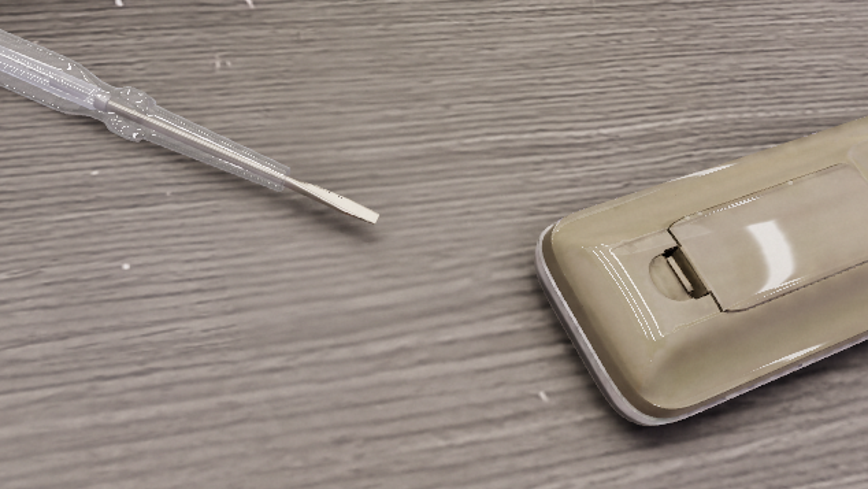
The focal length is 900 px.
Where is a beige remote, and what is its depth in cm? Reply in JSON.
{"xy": [634, 344], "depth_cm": 18.6}
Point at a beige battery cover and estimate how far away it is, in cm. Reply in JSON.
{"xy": [737, 269], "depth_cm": 19.4}
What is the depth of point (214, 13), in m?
0.241
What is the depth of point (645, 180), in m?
0.233
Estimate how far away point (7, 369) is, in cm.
18.5
